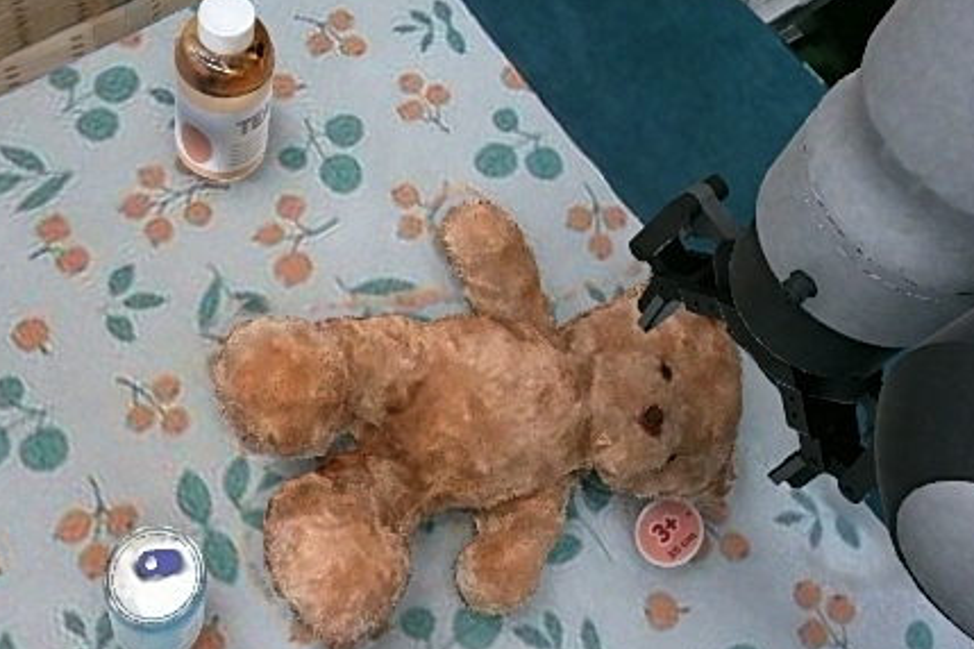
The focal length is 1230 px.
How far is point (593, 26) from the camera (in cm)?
106.8
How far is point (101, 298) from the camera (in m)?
0.879
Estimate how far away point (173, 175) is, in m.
0.936
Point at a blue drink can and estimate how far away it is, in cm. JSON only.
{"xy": [153, 577], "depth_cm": 67.3}
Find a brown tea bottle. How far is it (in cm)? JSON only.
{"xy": [234, 132], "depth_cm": 87.1}
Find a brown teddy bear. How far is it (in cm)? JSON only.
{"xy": [423, 400], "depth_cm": 80.0}
